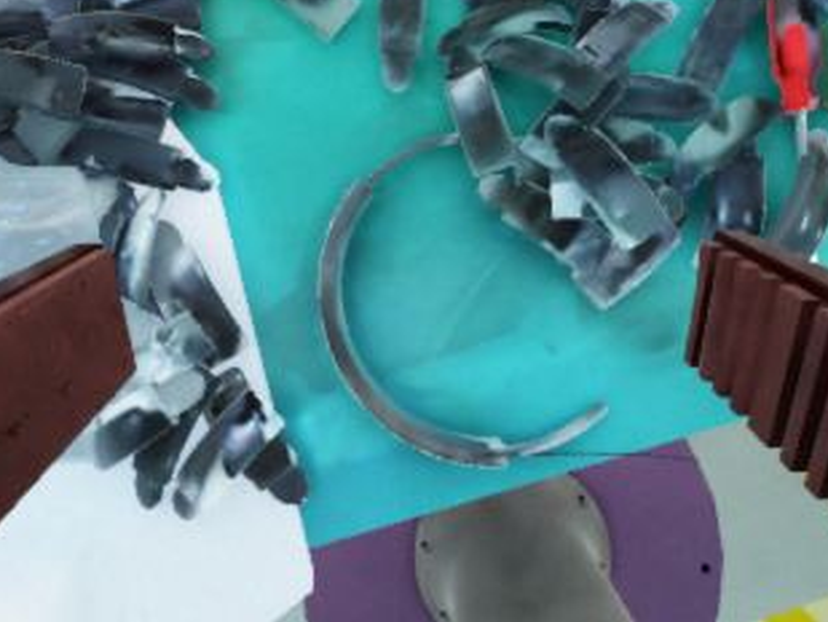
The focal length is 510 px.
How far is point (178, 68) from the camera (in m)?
0.270
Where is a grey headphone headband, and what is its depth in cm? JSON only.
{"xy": [355, 197], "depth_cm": 25.5}
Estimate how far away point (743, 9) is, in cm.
27.9
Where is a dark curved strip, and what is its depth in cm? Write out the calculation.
Location: (38, 79)
Edge pixels: (8, 102), (18, 51)
Apparent size = √((18 - 8)² + (102 - 51)²) = 52 px
Actual size ≈ 2.5 cm
Depth = focal length × actual size / apparent size = 510 × 2.5 / 52 = 24.5 cm
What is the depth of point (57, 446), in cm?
6.3
